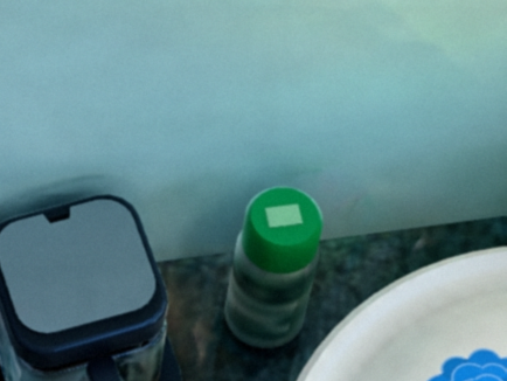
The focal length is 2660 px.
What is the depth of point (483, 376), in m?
1.187
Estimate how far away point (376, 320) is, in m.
1.218
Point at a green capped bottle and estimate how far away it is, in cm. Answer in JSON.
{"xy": [271, 312], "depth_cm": 132.5}
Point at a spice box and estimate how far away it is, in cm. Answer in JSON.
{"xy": [95, 270], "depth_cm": 127.0}
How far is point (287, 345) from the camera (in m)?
1.366
